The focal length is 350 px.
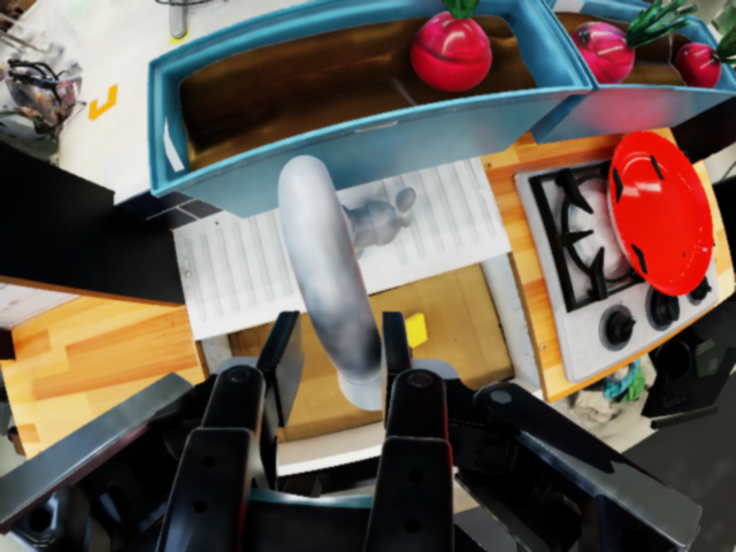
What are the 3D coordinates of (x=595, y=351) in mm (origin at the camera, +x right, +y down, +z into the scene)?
(230, 76, 295)

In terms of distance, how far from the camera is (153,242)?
0.905ft

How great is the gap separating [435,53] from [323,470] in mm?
913

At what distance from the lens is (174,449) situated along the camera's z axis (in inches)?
2.70

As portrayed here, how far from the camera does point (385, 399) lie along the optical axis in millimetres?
86

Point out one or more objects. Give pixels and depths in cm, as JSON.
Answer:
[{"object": "stove knob", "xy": [669, 312], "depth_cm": 27.7}, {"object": "radish plant", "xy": [451, 61], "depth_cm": 17.3}, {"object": "red plate", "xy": [649, 219], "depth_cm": 28.2}, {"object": "grey faucet", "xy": [313, 232], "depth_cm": 9.8}]

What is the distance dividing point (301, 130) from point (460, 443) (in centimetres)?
17.5

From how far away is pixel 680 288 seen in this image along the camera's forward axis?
269 millimetres

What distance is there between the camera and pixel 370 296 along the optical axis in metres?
0.41

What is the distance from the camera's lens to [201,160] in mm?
182

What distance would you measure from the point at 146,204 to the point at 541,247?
357 millimetres

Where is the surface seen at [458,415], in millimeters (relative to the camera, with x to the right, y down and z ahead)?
(20, 31, 71)

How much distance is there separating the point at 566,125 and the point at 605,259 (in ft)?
0.47

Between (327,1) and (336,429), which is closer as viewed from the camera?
(327,1)

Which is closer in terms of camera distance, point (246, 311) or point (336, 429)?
point (246, 311)

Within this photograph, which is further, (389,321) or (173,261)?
(173,261)

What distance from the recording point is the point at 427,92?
20.2 centimetres

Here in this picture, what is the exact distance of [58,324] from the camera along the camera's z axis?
31.0cm
